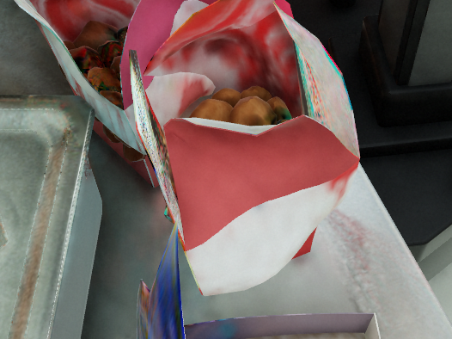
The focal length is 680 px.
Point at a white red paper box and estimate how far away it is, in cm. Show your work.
Pixel: (265, 223)
Opposite edges: (202, 8), (299, 256)
Size in the image = sqrt((299 - 202)^2 + (256 - 8)^2) = 266 px
Actual size ≈ 13.4 cm
Distance from the camera = focal length * actual size / size in the image = 680 * 13.4 / 266 = 34.3 cm
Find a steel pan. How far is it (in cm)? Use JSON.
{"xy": [81, 270], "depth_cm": 39.6}
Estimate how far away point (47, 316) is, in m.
0.31
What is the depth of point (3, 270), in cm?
32.9
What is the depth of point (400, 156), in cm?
111.0
